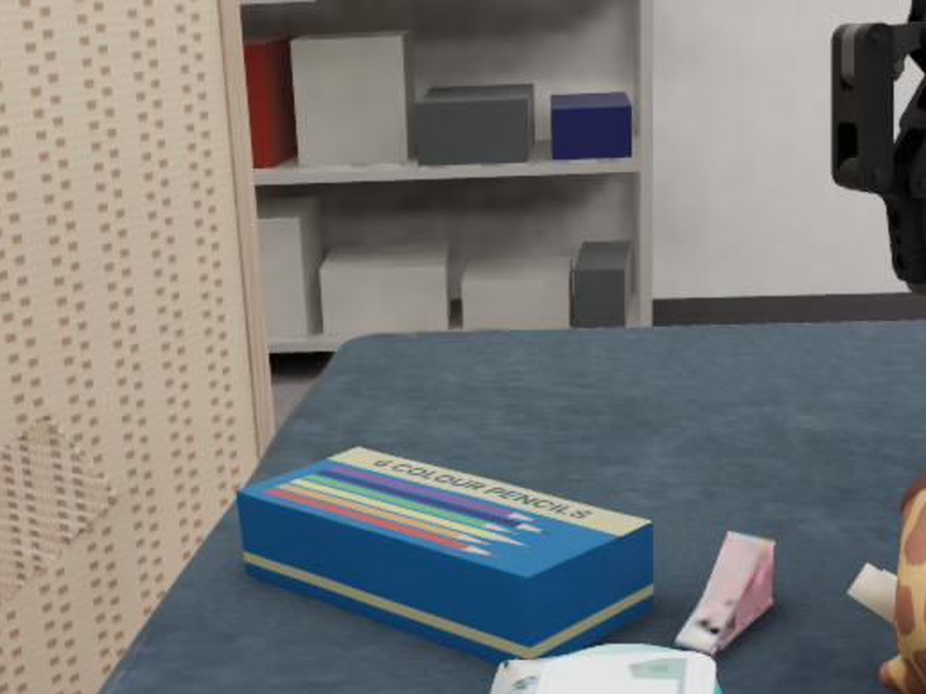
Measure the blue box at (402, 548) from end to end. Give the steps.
Actual size ≈ 23.3 cm
Opposite edges: (237, 506), (647, 611)
Size in the image = √((647 - 237)² + (611 - 506)²) = 423 px
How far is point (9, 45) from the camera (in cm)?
145.8
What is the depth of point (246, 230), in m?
1.776
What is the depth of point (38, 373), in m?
1.553
